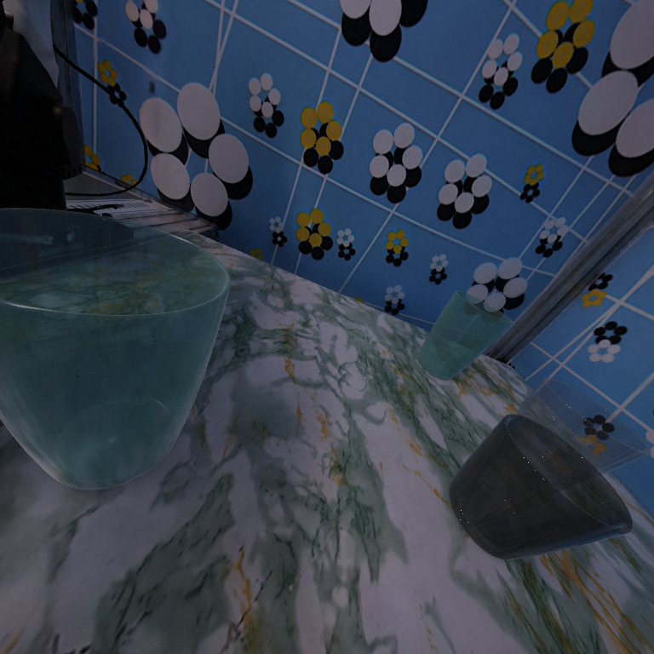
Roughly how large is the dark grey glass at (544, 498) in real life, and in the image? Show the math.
Physical size ≈ 9.5 cm
Endpoints: (493, 556), (582, 456)
Apparent size = √((582 - 493)² + (556 - 456)²) = 134 px
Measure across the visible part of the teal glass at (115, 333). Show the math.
Physical size ≈ 12.6 cm
Endpoints: (115, 218), (115, 486)
Apparent size = 486 - 218 = 268 px
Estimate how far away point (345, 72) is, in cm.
39.6
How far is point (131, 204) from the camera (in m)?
0.432
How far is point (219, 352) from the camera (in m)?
0.228
